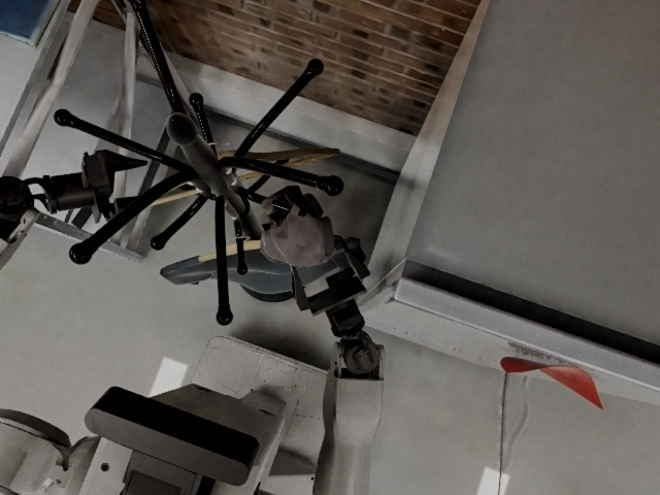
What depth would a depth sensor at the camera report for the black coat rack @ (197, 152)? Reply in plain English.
I'd say 27.1 inches.
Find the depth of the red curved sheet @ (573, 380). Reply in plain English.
That's 36.5 inches.
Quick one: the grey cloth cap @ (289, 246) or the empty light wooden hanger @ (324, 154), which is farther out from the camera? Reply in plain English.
I think the empty light wooden hanger.
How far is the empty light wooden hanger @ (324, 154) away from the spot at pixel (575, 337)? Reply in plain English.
Best guess: 23.2 inches.
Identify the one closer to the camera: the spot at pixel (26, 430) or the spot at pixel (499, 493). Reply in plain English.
Looks like the spot at pixel (26, 430).
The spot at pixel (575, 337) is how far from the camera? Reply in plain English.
About 31.5 inches.
